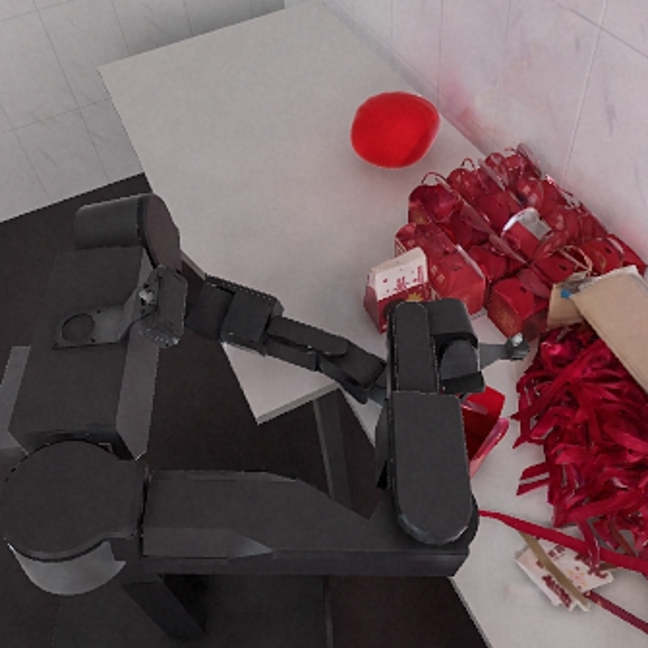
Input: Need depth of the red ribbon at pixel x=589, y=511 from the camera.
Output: 109.3 centimetres
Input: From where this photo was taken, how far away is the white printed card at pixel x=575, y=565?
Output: 105.7 centimetres
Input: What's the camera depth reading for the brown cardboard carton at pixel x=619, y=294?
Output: 110.7 centimetres
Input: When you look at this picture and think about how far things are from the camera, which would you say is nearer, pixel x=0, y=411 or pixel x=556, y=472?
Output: pixel x=0, y=411
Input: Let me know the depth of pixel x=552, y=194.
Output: 143.5 centimetres
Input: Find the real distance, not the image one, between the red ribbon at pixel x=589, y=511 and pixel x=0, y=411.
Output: 87.1 centimetres
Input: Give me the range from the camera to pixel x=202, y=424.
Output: 213.1 centimetres
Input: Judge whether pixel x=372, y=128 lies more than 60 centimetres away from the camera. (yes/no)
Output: yes
